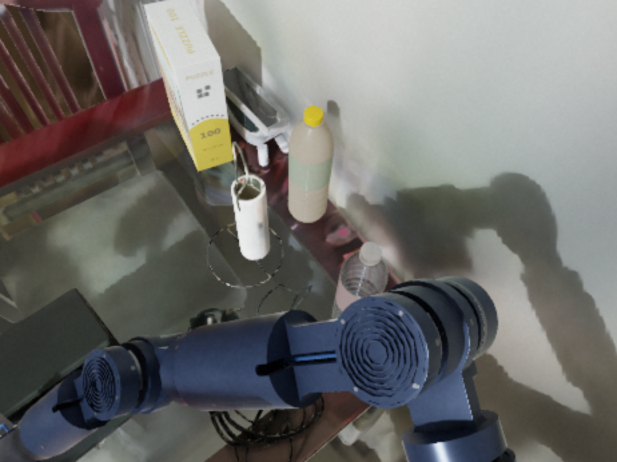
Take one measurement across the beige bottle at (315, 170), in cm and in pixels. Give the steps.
Physical span ≈ 7.2 cm
Opposite edges: (288, 170), (331, 170)
Span in the image = 331 - 288 = 43 px
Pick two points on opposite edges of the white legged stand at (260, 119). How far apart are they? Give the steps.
Physical span ≈ 19.6 cm
Opposite edges: (226, 70), (283, 152)
Span in the image = √((283 - 226)² + (152 - 70)²) = 100 px
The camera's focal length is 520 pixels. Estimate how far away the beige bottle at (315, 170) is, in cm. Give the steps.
Depth = focal length × physical span / span in the image = 520 × 7.2 / 43 = 87.1 cm
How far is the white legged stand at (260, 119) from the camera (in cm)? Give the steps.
Depth = focal length × physical span / span in the image = 520 × 19.6 / 100 = 101.9 cm
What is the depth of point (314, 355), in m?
0.382
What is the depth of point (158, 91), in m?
1.139
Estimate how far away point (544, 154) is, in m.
0.561
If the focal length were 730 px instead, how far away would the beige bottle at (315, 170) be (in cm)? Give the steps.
Depth = focal length × physical span / span in the image = 730 × 7.2 / 43 = 122.2 cm
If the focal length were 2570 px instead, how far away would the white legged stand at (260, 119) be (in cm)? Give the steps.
Depth = focal length × physical span / span in the image = 2570 × 19.6 / 100 = 503.7 cm
